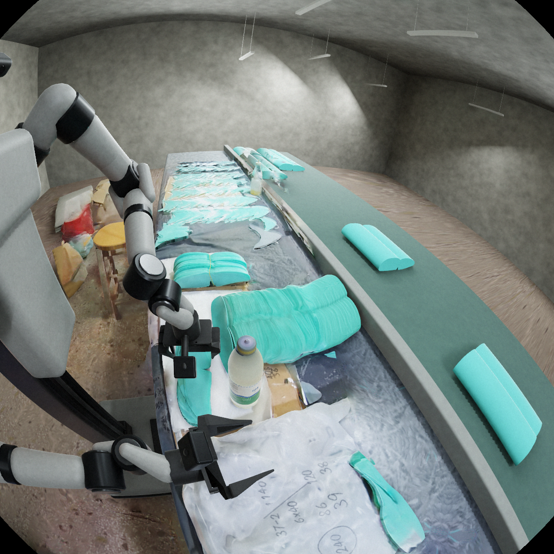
If I drew a straight line from the translucent bottle @ (x=245, y=380) to the point at (x=126, y=235), how long would it be, in cm? Digits only. 34.2
depth check: the translucent bottle @ (x=245, y=380) vs the point at (x=106, y=242), which is farther point at (x=106, y=242)
How far from the point at (x=56, y=412) is the point at (x=106, y=242), in cm? Digits only. 103.9
distance camera the point at (x=126, y=235)
(in cm) Digits only. 41.2
I want to know how far the point at (x=187, y=288) is from the camera. (in cm) Digits only. 78.1
Range to the point at (x=353, y=520), in cm? Digits only. 31.7
